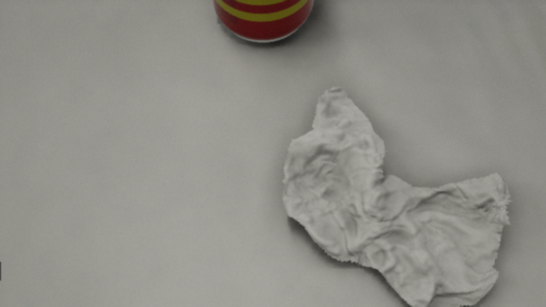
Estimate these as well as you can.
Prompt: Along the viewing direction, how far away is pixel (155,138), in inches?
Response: 13.0

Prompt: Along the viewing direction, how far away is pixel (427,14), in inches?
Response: 14.3

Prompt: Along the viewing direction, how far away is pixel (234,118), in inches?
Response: 13.2

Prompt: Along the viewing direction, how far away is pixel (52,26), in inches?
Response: 14.4

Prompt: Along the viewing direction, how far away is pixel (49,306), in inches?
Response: 11.5

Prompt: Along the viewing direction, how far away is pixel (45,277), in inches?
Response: 11.7

